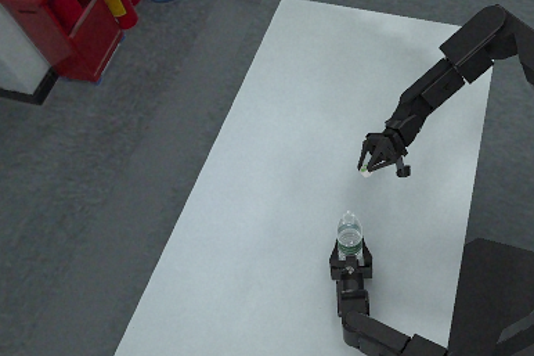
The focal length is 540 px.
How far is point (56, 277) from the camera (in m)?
2.156
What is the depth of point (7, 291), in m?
2.133
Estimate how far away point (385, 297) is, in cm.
135.3
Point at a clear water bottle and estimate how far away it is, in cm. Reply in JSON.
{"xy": [353, 237], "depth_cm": 126.3}
